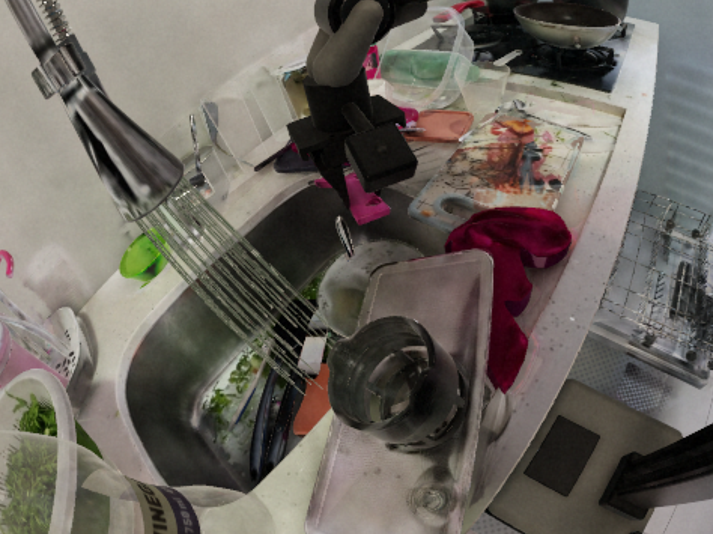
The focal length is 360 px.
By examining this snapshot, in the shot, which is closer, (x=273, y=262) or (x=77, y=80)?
(x=77, y=80)

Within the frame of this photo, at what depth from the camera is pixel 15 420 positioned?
24.4 cm

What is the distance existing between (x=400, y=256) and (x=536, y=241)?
24.7 centimetres

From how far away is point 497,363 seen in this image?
0.253 m

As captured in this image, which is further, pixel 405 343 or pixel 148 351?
pixel 148 351

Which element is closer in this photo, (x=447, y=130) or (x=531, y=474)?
(x=447, y=130)

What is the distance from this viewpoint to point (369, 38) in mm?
233

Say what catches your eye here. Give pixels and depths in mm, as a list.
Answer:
- orange rectangular slab [450,131]: 498 mm
- clear plastic bottle [47,482]: 90 mm
- white perforated holder [59,328]: 449 mm

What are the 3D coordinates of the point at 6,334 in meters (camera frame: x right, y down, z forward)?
(-0.413, 0.087, 0.274)

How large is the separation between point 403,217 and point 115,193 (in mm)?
396

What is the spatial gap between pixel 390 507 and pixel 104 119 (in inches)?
12.27

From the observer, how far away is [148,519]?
0.134 m

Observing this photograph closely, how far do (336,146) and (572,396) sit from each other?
0.996 m

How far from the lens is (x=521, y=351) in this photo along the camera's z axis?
0.248 meters

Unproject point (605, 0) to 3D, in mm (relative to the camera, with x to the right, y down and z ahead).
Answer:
(538, -572, 484)

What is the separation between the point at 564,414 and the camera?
84.9 cm

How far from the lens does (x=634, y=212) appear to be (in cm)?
101.8

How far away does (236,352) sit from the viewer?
1.899 feet
